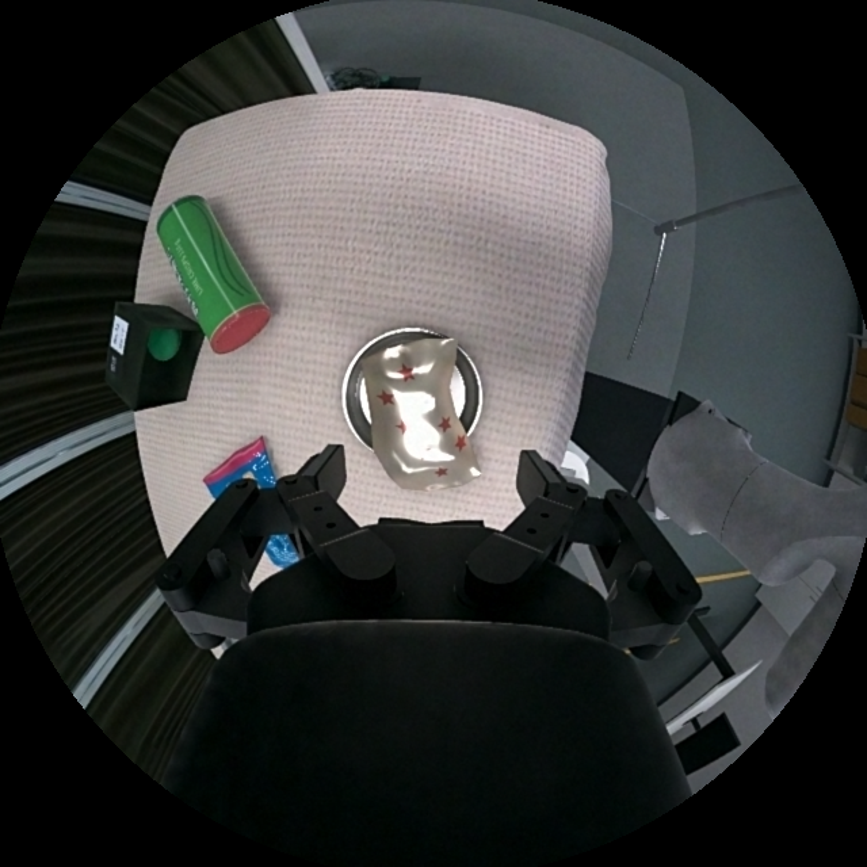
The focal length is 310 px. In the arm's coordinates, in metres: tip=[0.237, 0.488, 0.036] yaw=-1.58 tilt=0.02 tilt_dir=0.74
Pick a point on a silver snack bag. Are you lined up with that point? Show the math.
Silver snack bag: at (421, 458)
Spot straight below the gripper: (434, 403)
Offset right in the image ≈ -0.010 m
Offset up in the image ≈ -0.052 m
Image right, in the arm's axes = (cos(yaw), sin(yaw)) = (cos(-1.58), sin(-1.58)) = (-0.009, -1.000)
Image up, in the arm's axes = (-sin(yaw), cos(yaw)) = (1.000, -0.009)
Move = offset right · image right + offset up · image up = -0.010 · (-0.009, -1.000) + (-0.052) · (1.000, -0.009) = (-0.052, 0.010) m
Goal = tip + move = (0.237, 0.488) + (-0.052, 0.010) = (0.185, 0.498) m
Length of the move = √((-0.052)² + 0.010²) = 0.053 m
Lined up (within 0.02 m)? 0.053 ≥ 0.02, so no
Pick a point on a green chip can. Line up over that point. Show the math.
Green chip can: at (222, 286)
Spot straight below the gripper: (434, 403)
Offset right in the image ≈ -0.202 m
Offset up in the image ≈ 0.117 m
Image right, in the arm's axes = (cos(yaw), sin(yaw)) = (cos(-1.58), sin(-1.58)) = (-0.009, -1.000)
Image up, in the arm's axes = (-sin(yaw), cos(yaw)) = (1.000, -0.009)
Move = offset right · image right + offset up · image up = -0.202 · (-0.009, -1.000) + 0.117 · (1.000, -0.009) = (0.119, 0.201) m
Goal = tip + move = (0.237, 0.488) + (0.119, 0.201) = (0.356, 0.689) m
Length of the move = √(0.119² + 0.201²) = 0.234 m
Lined up already (within 0.02 m)? 0.234 ≥ 0.02, so no
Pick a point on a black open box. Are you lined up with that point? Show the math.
Black open box: at (123, 358)
Spot straight below the gripper: (434, 403)
Offset right in the image ≈ -0.352 m
Offset up in the image ≈ 0.064 m
Image right, in the arm's axes = (cos(yaw), sin(yaw)) = (cos(-1.58), sin(-1.58)) = (-0.009, -1.000)
Image up, in the arm's axes = (-sin(yaw), cos(yaw)) = (1.000, -0.009)
Move = offset right · image right + offset up · image up = -0.352 · (-0.009, -1.000) + 0.064 · (1.000, -0.009) = (0.067, 0.351) m
Goal = tip + move = (0.237, 0.488) + (0.067, 0.351) = (0.304, 0.839) m
Length of the move = √(0.067² + 0.351²) = 0.357 m
Lined up (within 0.02 m)? 0.357 ≥ 0.02, so no
